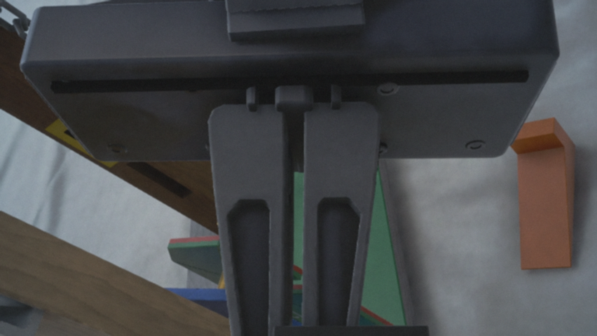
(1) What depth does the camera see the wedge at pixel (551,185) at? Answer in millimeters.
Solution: 343
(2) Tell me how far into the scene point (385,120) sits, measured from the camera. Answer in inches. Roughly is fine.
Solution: 6
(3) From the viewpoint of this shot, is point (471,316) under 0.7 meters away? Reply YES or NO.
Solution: YES
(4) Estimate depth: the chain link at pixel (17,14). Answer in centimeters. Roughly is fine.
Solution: 35
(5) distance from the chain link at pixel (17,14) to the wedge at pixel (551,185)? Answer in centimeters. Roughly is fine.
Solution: 30
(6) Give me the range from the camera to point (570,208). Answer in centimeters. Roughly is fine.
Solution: 34
